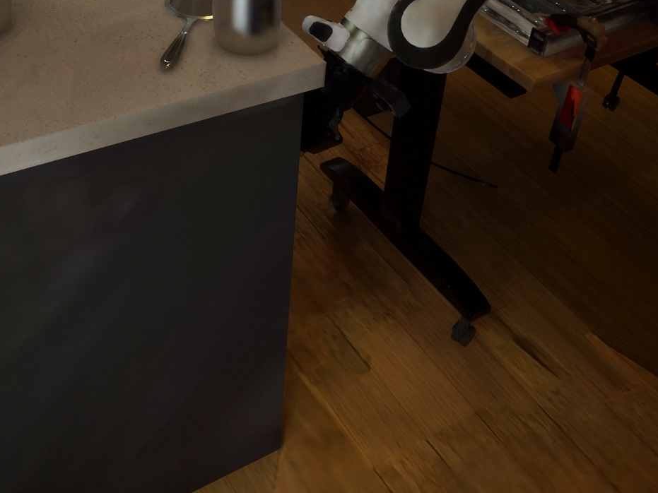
Seen from the camera, of point (x=487, y=277) and the cocktail shaker seen at (x=252, y=12) the further one is point (x=487, y=277).
Looking through the camera, point (x=656, y=100) is about 2.73 m away.
Between point (x=297, y=327) and point (x=117, y=409), the one more in the foreground is point (x=117, y=409).
Measured from the camera, the farther of point (x=467, y=482) and point (x=586, y=28) is point (x=467, y=482).
Seen from the camera, point (x=108, y=364) lies at a depth of 1.17 m.
Going straight from point (x=656, y=100) to the cocktail shaker seen at (x=252, y=12) covers 2.17 m.
A string stretched from point (x=108, y=364) to point (x=487, y=277) would measure 1.14 m.
